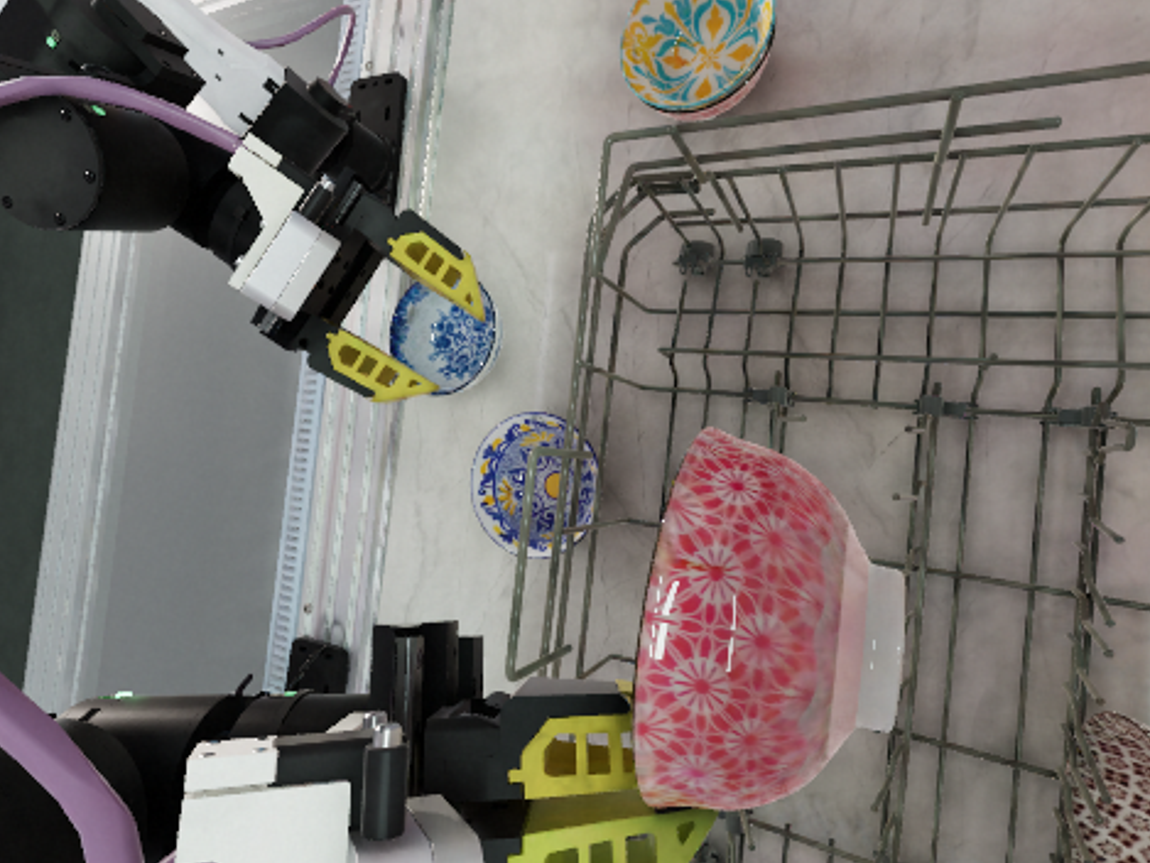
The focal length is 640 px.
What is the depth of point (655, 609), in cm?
15.7
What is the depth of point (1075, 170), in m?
0.437
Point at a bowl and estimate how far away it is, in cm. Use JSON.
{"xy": [761, 636], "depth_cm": 15.4}
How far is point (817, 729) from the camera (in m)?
0.159
